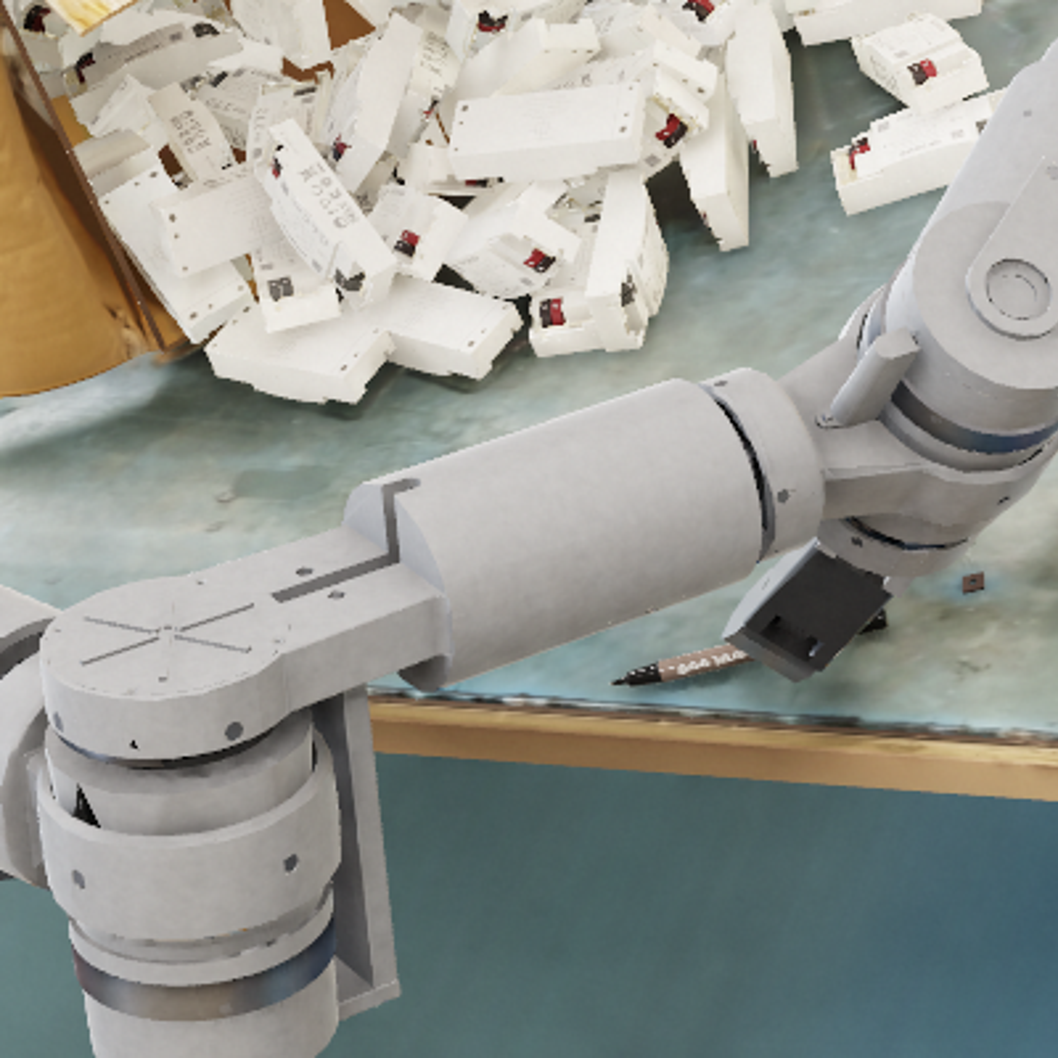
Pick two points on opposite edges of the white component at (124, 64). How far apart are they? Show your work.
Actual span ≈ 9.2 cm
Opposite edges: (66, 91), (231, 18)
Span in pixels = √((231 - 66)² + (91 - 18)²) = 180 px
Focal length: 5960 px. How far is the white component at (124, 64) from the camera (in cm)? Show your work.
Distance = focal length · actual span / span in pixels = 5960 · 9.2 / 180 = 304.6 cm
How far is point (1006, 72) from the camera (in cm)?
291.3
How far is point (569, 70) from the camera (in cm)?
293.4
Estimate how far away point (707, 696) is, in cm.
264.9
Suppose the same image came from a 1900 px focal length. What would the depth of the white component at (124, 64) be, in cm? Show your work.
Distance = focal length · actual span / span in pixels = 1900 · 9.2 / 180 = 97.1 cm
